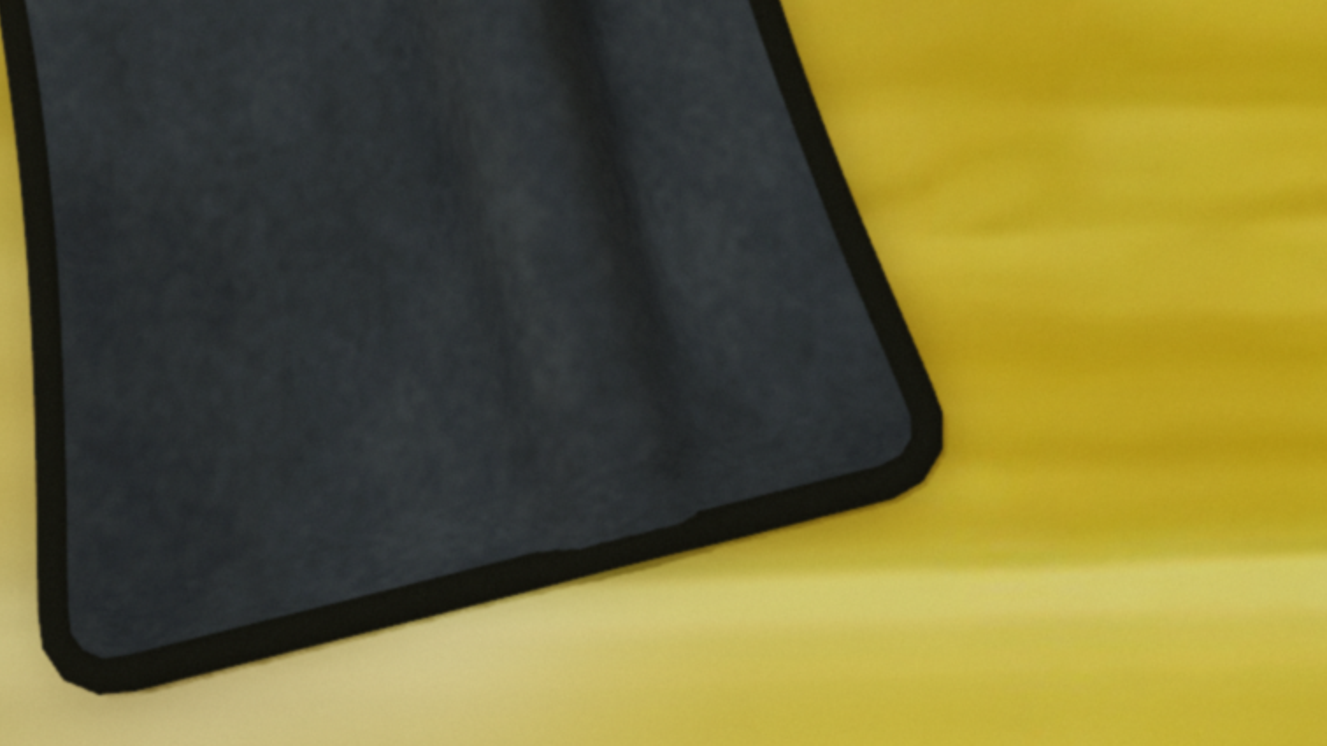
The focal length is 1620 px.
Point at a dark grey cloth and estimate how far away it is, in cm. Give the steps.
Location: (381, 374)
Edges: (23, 217), (828, 136)
Size in the image = √((828 - 23)² + (217 - 136)²) = 809 px
Real size ≈ 14.4 cm
Distance = focal length × real size / size in the image = 1620 × 14.4 / 809 = 28.8 cm
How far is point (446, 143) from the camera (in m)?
0.289
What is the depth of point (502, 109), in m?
0.275
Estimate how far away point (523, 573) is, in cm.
27.2
